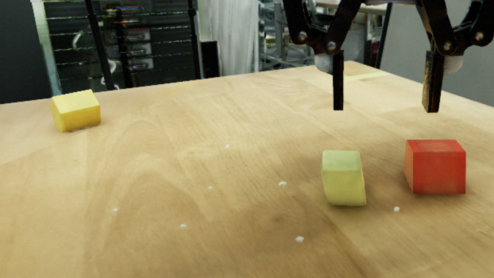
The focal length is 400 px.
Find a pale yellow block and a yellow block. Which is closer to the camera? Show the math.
Pale yellow block: pixel (340, 183), depth: about 28.4 cm
Yellow block: pixel (77, 104), depth: about 43.6 cm
Comparison: 28.4 < 43.6
Answer: pale yellow block
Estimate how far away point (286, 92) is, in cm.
57.2
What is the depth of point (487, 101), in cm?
87.8
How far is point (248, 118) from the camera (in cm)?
47.0
